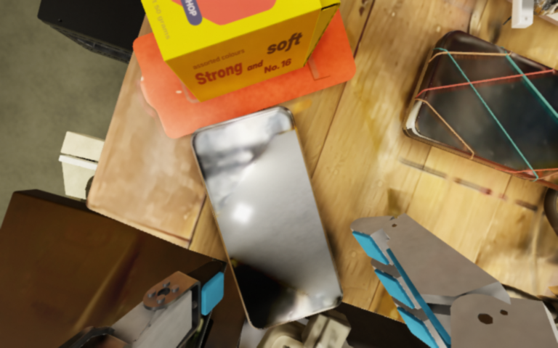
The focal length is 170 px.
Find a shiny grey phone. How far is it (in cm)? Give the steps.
Position in the image: (269, 185)
Edges: (238, 116), (296, 319)
Size in pixels = sqrt((296 - 238)^2 + (319 - 116)^2) = 211 px
Physical size: about 16.1 cm
Depth = focal length * physical size / size in pixels = 170 * 16.1 / 211 = 13.0 cm
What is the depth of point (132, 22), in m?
0.48
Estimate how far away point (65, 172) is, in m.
0.57
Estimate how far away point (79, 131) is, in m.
0.83
